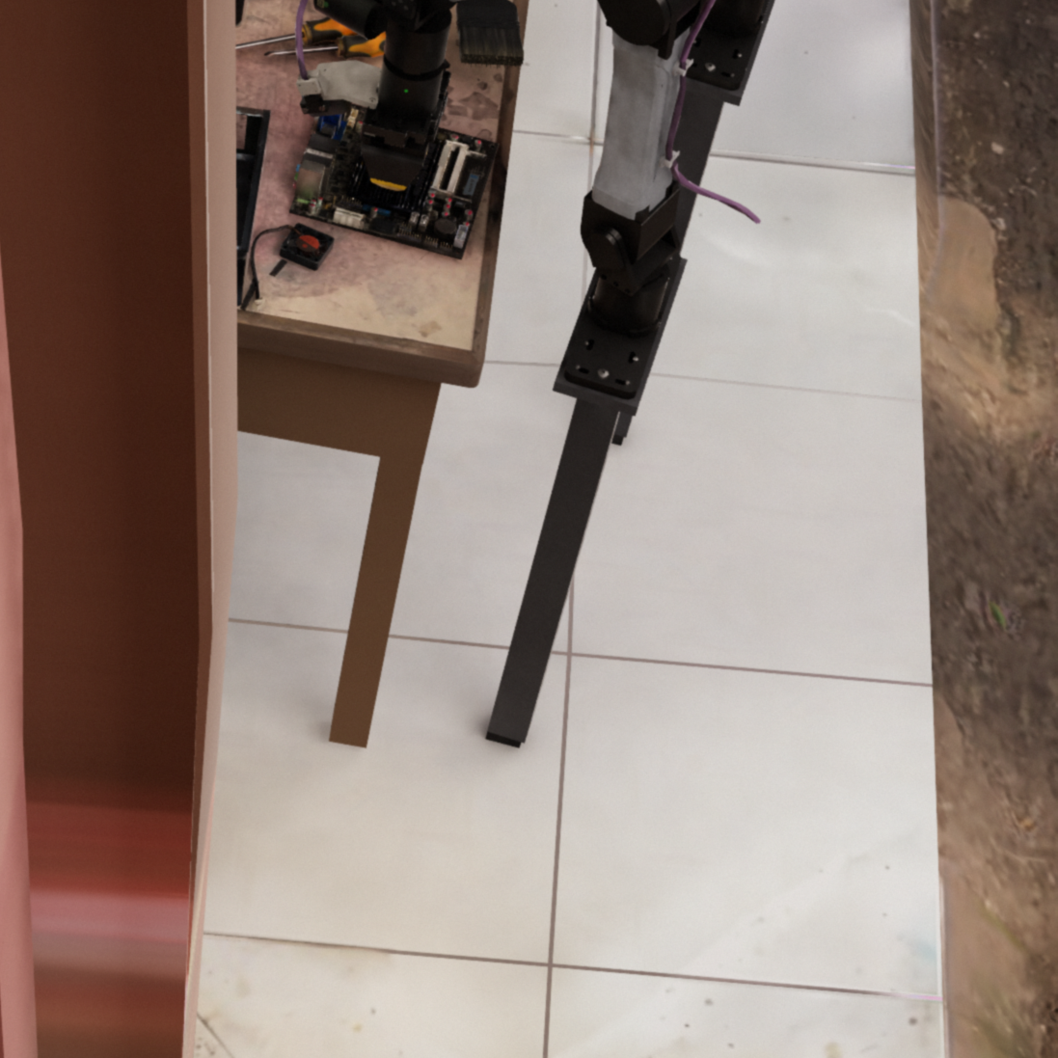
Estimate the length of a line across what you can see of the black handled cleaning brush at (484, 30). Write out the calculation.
Actual size: about 6.4 cm
Edges: (458, 34), (519, 27)
Size in the image = sqrt((519 - 458)^2 + (34 - 27)^2) = 61 px
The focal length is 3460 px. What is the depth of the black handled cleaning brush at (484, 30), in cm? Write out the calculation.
Depth = focal length * actual size / size in the image = 3460 * 6.4 / 61 = 363.0 cm
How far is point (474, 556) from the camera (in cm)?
387.2
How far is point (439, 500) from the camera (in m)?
3.923
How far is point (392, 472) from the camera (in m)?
3.351
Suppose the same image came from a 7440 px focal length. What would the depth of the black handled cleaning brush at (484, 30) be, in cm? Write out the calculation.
Depth = focal length * actual size / size in the image = 7440 * 6.4 / 61 = 780.6 cm
